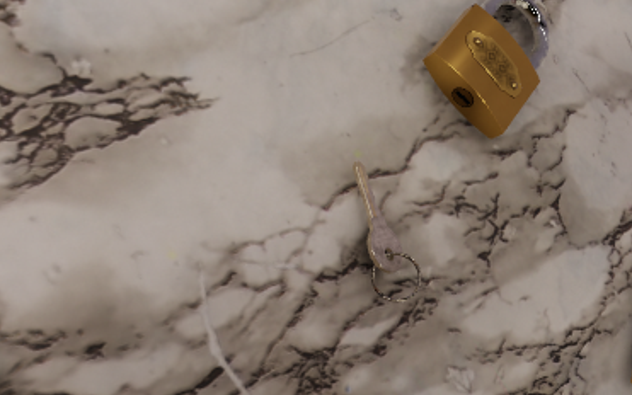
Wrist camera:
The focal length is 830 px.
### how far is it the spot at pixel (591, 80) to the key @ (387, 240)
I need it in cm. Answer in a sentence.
The distance of the spot at pixel (591, 80) from the key @ (387, 240) is about 12.8 centimetres.

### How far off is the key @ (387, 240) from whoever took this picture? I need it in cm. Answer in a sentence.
The distance from the camera to the key @ (387, 240) is 25.8 centimetres.

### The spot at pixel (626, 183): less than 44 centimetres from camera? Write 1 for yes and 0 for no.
1

